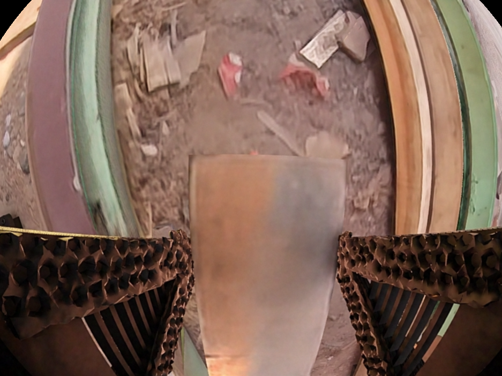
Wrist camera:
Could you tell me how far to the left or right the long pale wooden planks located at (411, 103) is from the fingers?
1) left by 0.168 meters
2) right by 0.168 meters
2
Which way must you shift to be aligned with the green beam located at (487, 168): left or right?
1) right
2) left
1
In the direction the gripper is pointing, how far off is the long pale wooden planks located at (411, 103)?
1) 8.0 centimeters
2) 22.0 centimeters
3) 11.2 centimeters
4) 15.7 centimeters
3
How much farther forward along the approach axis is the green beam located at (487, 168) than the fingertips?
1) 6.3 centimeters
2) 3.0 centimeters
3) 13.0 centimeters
3
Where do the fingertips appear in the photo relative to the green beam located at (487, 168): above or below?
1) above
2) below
2
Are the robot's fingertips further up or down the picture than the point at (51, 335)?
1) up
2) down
1
